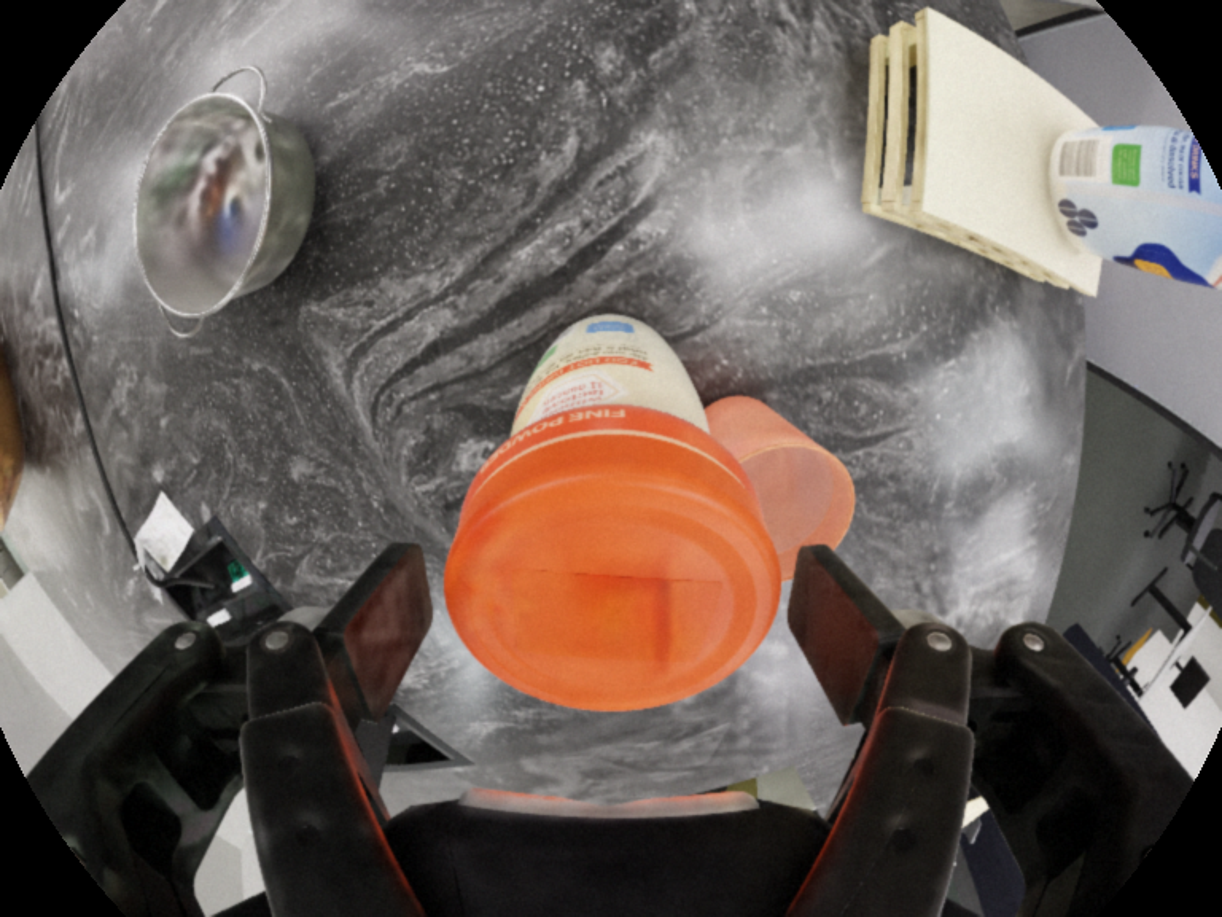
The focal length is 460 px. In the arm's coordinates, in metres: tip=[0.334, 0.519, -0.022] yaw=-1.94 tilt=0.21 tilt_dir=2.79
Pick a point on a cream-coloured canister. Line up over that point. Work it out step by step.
Cream-coloured canister: pixel (643, 398)
Spot straight below the gripper: (609, 519)
Error right in the image ~ 0.010 m
Error up in the image ~ 0.032 m
Image right, in the arm's axes = (cos(yaw), sin(yaw)) = (cos(-1.94), sin(-1.94)) = (-0.361, -0.933)
Image up, in the arm's axes = (-sin(yaw), cos(yaw)) = (0.933, -0.361)
Move = error right * image right + error up * image up = 0.010 * (-0.361, -0.933) + 0.032 * (0.933, -0.361) = (0.026, -0.021) m
New position = tip + move = (0.334, 0.519) + (0.026, -0.021) = (0.360, 0.498) m
Distance to move = sqrt(0.026**2 + (-0.021)**2) = 0.033 m
Already lined up (within 0.02 m)? 0.033 >= 0.02, so no
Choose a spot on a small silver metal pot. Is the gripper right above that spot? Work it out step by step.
Small silver metal pot: pixel (207, 250)
Spot straight below the gripper: (609, 519)
Error right in the image ~ -0.258 m
Error up in the image ~ 0.105 m
Image right, in the arm's axes = (cos(yaw), sin(yaw)) = (cos(-1.94), sin(-1.94)) = (-0.361, -0.933)
Image up, in the arm's axes = (-sin(yaw), cos(yaw)) = (0.933, -0.361)
Move = error right * image right + error up * image up = -0.258 * (-0.361, -0.933) + 0.105 * (0.933, -0.361) = (0.191, 0.203) m
New position = tip + move = (0.334, 0.519) + (0.191, 0.203) = (0.525, 0.722) m
Distance to move = sqrt(0.191**2 + 0.203**2) = 0.279 m
Lined up (within 0.02 m)? 0.279 >= 0.02, so no
